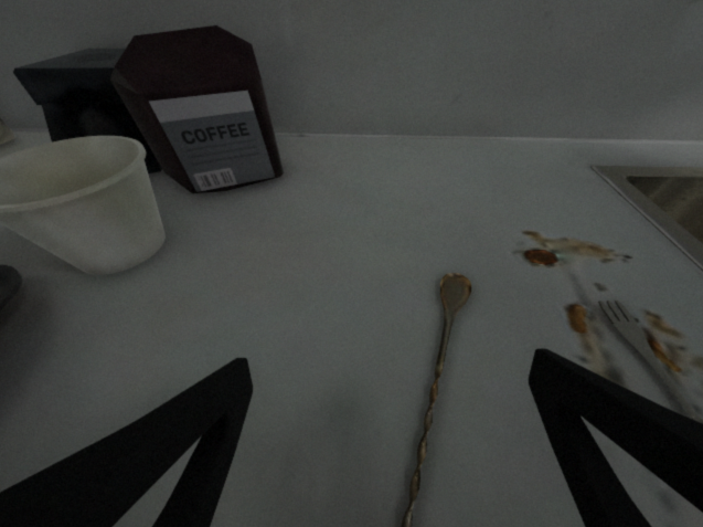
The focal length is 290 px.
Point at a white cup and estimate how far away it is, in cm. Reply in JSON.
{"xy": [112, 224], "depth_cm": 18.9}
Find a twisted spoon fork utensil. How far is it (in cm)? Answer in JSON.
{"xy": [460, 293], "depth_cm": 20.3}
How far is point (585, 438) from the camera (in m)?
0.074
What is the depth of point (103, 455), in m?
0.048
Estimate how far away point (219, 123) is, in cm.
25.9
